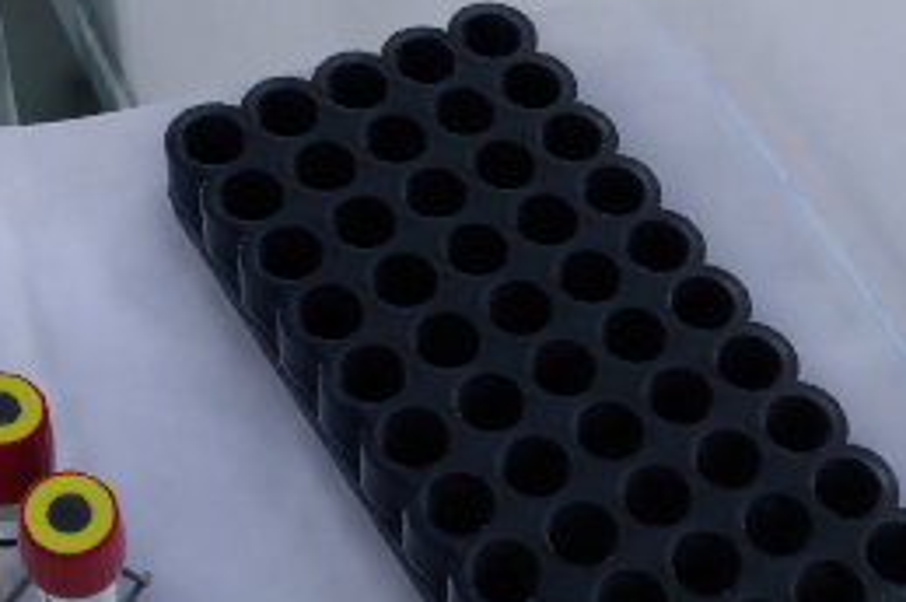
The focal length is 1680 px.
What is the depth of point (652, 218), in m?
0.376
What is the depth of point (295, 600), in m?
0.347
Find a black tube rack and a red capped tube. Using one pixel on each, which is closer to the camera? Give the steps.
Black tube rack: pixel (596, 589), depth ≈ 32.9 cm
Red capped tube: pixel (57, 519), depth ≈ 25.7 cm
Depths: 25.7 < 32.9
Closer: red capped tube
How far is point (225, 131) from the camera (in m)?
0.381
